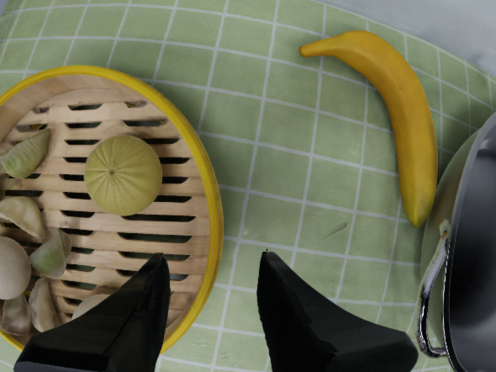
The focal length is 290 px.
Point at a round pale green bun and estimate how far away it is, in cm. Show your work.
Position in the image: (136, 179)
Opposite edges: (123, 134), (123, 215)
Span in pixels = 215 - 134 = 81 px
Actual span ≈ 5.1 cm
Distance = focal length * actual span / span in pixels = 290 * 5.1 / 81 = 18.3 cm
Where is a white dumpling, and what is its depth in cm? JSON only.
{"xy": [41, 301], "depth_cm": 18.6}
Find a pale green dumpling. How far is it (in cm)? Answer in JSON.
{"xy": [38, 148], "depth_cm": 19.2}
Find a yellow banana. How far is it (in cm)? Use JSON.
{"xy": [416, 172], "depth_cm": 20.2}
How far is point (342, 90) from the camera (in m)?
0.24
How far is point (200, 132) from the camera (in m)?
0.23
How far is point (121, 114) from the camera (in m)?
0.21
